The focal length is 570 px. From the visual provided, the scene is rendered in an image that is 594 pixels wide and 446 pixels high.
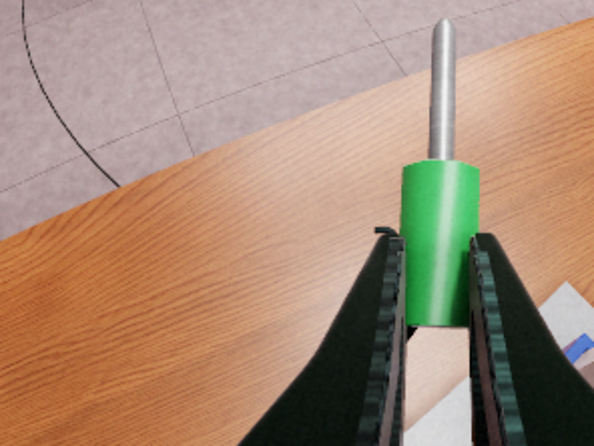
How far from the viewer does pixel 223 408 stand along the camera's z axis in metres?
0.41

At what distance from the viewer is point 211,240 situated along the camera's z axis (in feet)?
1.55

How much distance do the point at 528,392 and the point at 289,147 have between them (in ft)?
1.52

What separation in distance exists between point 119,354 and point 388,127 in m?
0.31

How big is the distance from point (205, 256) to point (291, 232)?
0.245 ft

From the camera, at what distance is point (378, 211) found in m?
0.47

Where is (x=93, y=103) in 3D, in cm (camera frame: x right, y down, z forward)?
(-57.6, -31.4, 149.4)

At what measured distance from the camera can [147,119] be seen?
1.46 m

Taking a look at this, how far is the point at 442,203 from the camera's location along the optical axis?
9.3 cm

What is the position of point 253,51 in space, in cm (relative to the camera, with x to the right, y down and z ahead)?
(-13.2, -47.3, 154.1)

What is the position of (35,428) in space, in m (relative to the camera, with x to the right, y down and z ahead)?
(-0.217, 0.163, 0.410)

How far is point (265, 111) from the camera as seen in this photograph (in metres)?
1.44

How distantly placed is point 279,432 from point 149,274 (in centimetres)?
42.6

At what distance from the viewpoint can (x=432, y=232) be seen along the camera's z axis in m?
0.09

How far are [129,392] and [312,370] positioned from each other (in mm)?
398

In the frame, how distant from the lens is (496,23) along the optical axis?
1.56 metres

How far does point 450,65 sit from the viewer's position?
104mm
